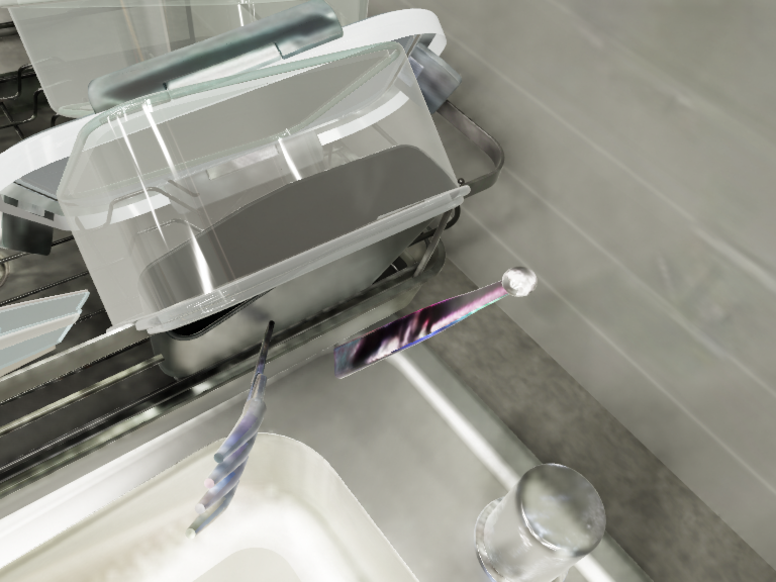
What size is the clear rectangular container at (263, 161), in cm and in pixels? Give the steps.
True span ≈ 15.0 cm
Opposite edges: (77, 244), (426, 105)
Span in the image = √((426 − 77)² + (244 − 105)²) = 376 px
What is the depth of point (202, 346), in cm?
23.6
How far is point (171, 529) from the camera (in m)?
0.389
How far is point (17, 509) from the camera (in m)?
0.282
